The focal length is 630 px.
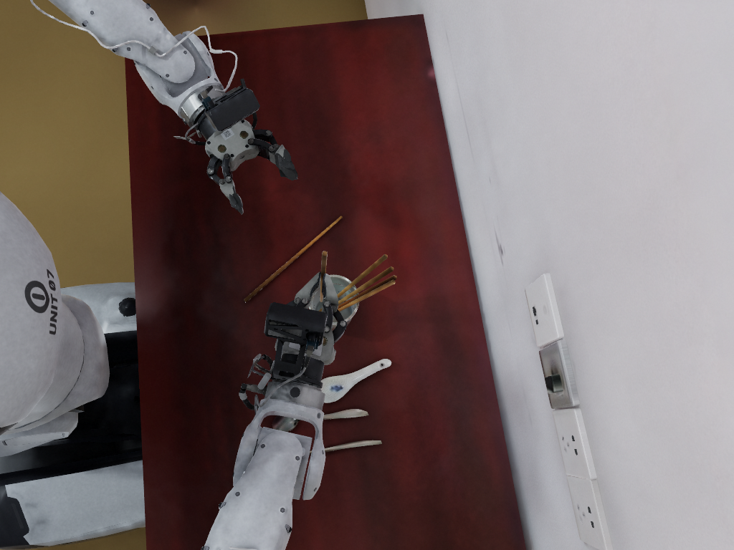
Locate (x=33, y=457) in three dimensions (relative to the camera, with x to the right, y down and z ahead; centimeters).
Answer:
(-83.6, 45.7, 157.7)

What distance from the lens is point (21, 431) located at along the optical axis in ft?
3.134

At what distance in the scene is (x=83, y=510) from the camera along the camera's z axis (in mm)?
1426

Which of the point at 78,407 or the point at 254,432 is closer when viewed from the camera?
the point at 254,432

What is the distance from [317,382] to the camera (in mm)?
791

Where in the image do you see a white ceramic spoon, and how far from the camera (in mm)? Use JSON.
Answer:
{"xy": [342, 383], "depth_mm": 1114}

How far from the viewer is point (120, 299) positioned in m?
1.535

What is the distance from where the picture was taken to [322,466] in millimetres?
755

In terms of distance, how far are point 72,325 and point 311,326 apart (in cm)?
44.5

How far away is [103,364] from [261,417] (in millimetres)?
424

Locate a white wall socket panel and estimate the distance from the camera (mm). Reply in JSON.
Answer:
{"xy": [570, 426], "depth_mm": 791}

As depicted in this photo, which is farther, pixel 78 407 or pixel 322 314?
pixel 78 407

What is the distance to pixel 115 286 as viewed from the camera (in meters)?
1.587

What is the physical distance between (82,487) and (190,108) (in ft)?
3.168

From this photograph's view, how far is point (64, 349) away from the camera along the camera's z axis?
2.906 feet

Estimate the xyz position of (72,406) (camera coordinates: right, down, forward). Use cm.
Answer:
(-46.1, 20.6, 98.5)

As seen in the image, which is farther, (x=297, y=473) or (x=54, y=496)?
(x=54, y=496)

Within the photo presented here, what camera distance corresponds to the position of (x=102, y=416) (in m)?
1.538

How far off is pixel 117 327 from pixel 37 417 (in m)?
0.620
